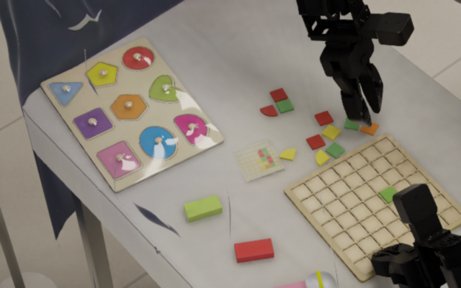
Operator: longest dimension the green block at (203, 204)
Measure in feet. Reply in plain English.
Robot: Around 0.2 feet, longest side.
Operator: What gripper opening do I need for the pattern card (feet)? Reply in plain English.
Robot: It's about 0.2 feet across.
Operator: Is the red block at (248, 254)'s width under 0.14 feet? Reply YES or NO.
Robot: YES
